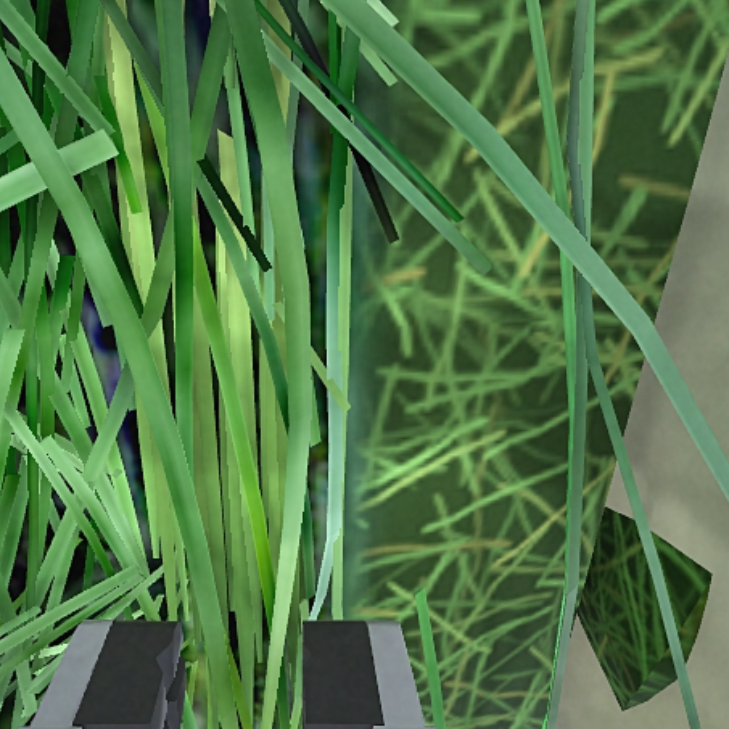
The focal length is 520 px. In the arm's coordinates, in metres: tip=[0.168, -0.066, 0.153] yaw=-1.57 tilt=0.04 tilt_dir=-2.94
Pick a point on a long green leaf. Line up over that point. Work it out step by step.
Long green leaf: pixel (119, 70)
Where the gripper would land: (262, 425)
Gap right in the image: about -0.031 m
Gap up in the image: about 0.090 m
Image right, in the arm's axes = (cos(yaw), sin(yaw)) = (cos(-1.57), sin(-1.57)) = (0.001, -1.000)
Image up, in the arm's axes = (-sin(yaw), cos(yaw)) = (1.000, 0.001)
Move = gap right * image right + gap up * image up = -0.031 * (0.001, -1.000) + 0.090 * (1.000, 0.001) = (0.090, 0.031) m
Target = tip + move = (0.168, -0.066) + (0.090, 0.031) = (0.258, -0.035) m
Length of the move = sqrt(0.090^2 + 0.031^2) = 0.095 m
Lined up before moving (within 0.02 m)? 0.095 >= 0.02, so no
